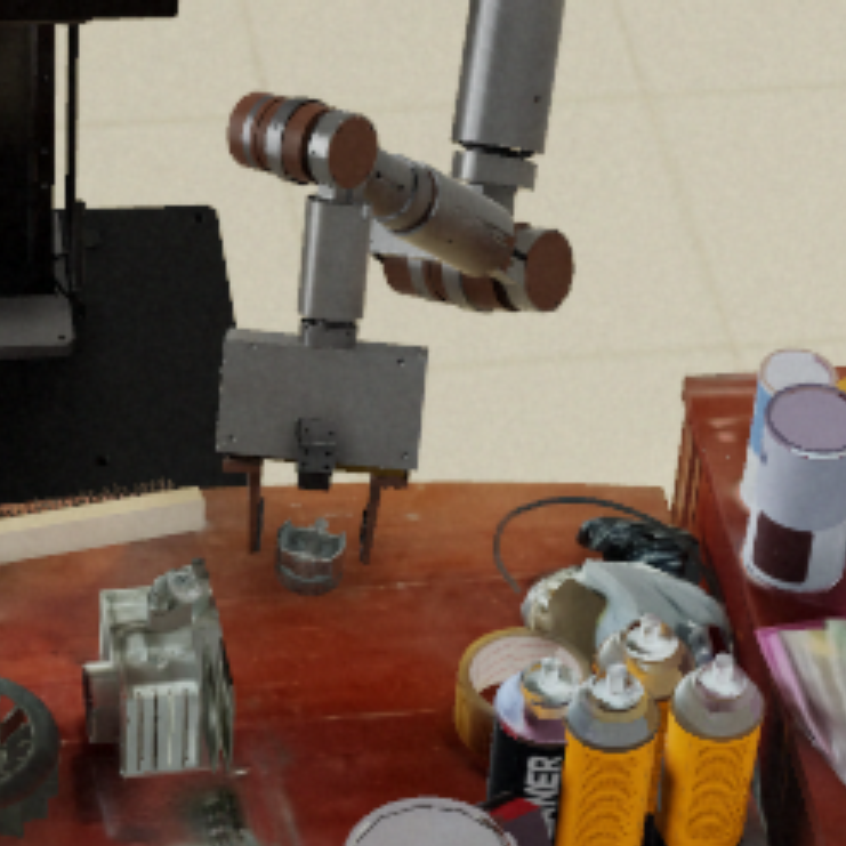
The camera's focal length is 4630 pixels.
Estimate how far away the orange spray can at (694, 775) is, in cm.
312.1
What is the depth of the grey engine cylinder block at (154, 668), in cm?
319.2
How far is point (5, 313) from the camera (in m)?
4.191
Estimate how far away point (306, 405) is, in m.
3.303
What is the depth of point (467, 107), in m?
3.555
